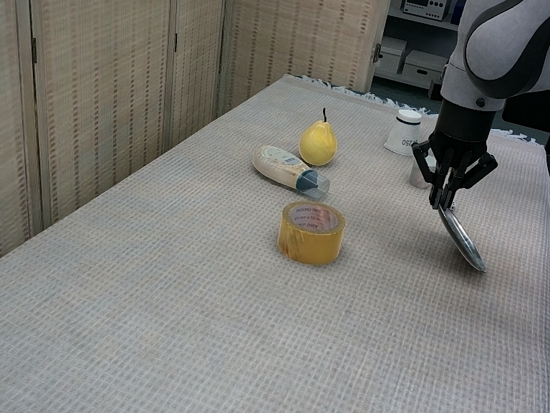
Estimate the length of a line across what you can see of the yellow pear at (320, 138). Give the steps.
Physical size: about 7.0 cm
Opposite edges: (308, 128), (335, 151)
Size in pixels = sqrt((335 - 308)^2 + (151 - 128)^2) = 35 px
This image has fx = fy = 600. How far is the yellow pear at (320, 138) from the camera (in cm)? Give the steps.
Distance from the camera = focal length * physical size / size in pixels = 600 * 7.0 / 35 = 120.0 cm
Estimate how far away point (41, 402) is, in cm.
60.6
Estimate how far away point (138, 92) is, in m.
1.228
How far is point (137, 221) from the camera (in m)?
0.916
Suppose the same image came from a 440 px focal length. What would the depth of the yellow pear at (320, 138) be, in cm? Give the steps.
Distance from the camera = focal length * physical size / size in pixels = 440 * 7.0 / 35 = 88.0 cm
